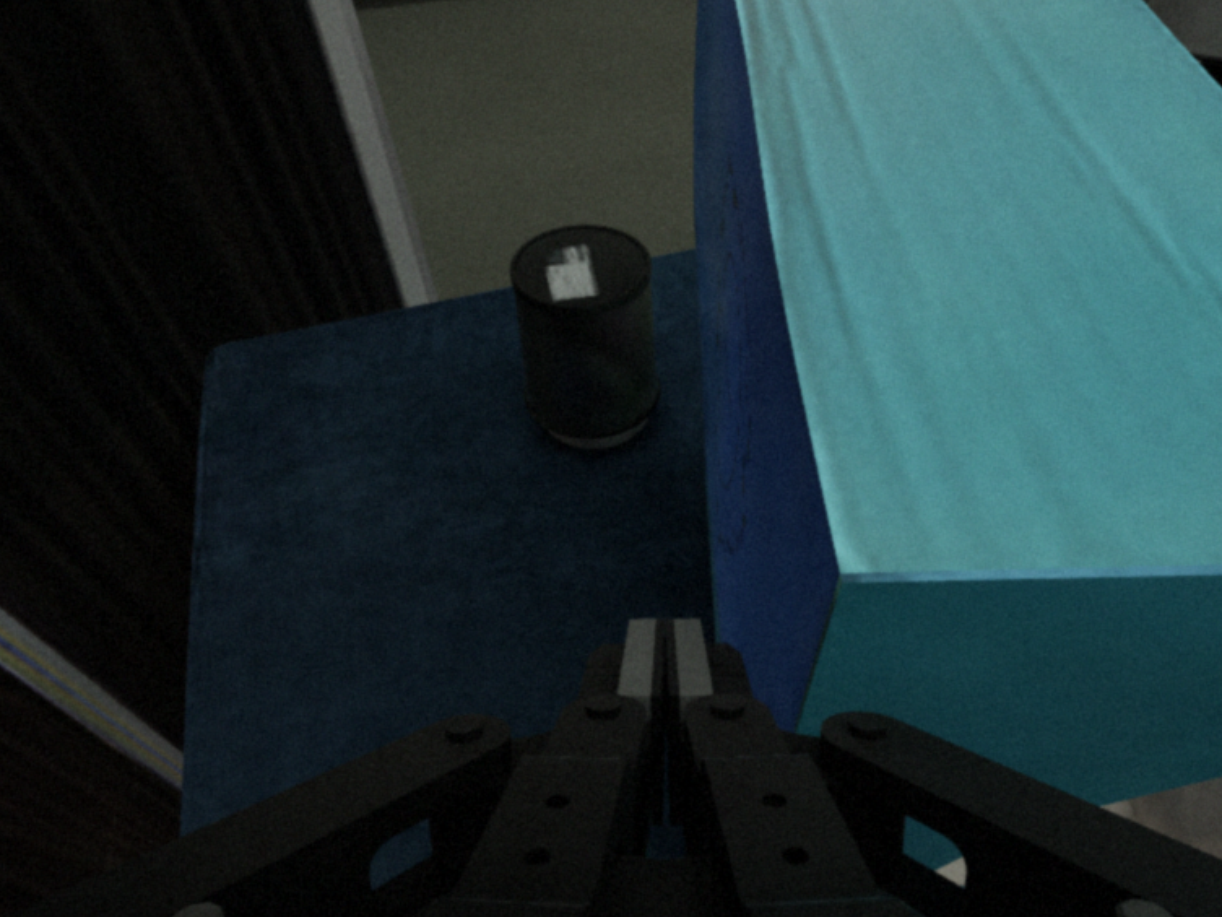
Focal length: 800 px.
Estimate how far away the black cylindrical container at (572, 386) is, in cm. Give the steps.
Physical size ≈ 12.5 cm
Edges: (577, 224), (593, 438)
Size in pixels = sqrt((593 - 577)^2 + (438 - 224)^2) = 215 px
Depth = focal length * physical size / size in pixels = 800 * 12.5 / 215 = 46.5 cm
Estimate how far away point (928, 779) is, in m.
0.094
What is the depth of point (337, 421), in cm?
54.8
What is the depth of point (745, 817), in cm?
7.9
